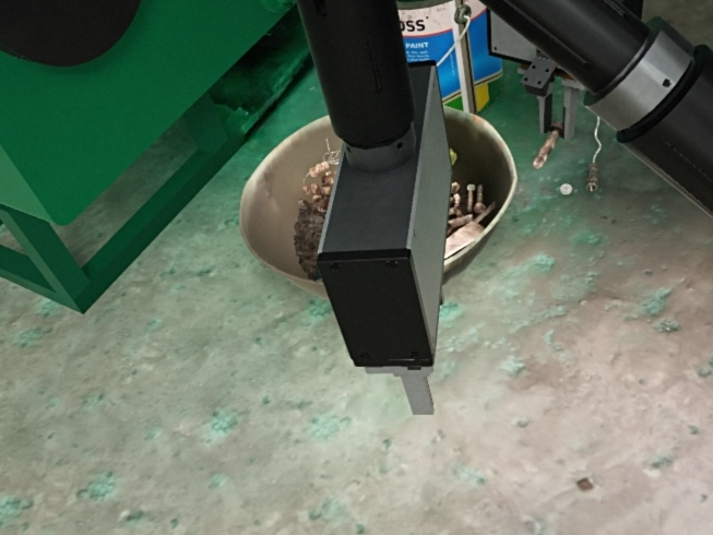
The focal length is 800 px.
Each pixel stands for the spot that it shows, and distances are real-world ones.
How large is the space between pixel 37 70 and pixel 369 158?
1.862 feet

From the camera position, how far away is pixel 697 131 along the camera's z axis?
344 millimetres

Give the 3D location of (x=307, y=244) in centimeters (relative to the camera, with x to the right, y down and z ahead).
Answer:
(-6.4, -3.0, 103.5)

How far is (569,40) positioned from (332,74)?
10.2 centimetres

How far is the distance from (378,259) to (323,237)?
32 mm

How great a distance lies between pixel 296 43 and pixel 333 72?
1079 mm

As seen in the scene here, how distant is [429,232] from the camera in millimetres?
413

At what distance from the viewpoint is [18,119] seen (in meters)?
0.822

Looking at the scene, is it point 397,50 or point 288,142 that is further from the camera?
point 288,142

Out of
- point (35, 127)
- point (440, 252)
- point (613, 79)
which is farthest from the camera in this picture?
point (35, 127)

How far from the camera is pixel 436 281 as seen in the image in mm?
429

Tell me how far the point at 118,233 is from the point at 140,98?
0.262m

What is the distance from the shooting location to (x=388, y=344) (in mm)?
405

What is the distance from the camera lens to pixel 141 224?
45.20 inches

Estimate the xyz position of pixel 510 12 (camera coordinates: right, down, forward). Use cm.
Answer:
(6.5, -10.8, 34.7)

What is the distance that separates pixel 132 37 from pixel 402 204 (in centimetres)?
64.6

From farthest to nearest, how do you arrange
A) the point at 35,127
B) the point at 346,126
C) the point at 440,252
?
the point at 35,127 > the point at 440,252 > the point at 346,126

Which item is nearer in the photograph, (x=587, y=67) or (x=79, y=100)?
(x=587, y=67)

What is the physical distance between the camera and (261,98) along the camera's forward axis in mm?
1299

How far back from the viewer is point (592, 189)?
103.6 cm

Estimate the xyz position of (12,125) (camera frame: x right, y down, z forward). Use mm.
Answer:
(-351, -145, 818)

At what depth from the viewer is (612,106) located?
352mm

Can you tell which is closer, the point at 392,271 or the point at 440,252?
the point at 392,271
